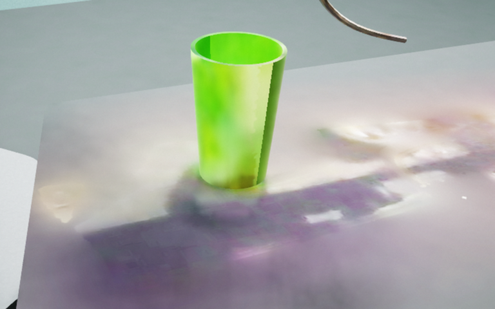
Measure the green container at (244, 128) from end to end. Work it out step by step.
True span ≈ 15.0 cm
Endpoints: (239, 31), (239, 189)
Span in pixels = 189 - 31 = 158 px
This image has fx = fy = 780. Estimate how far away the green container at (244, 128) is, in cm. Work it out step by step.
Depth = focal length * true span / span in pixels = 780 * 15.0 / 158 = 74.1 cm
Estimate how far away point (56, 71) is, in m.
1.603
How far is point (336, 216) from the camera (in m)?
0.708
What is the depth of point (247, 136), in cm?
71.0
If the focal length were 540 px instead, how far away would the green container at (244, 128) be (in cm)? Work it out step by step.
Depth = focal length * true span / span in pixels = 540 * 15.0 / 158 = 51.3 cm
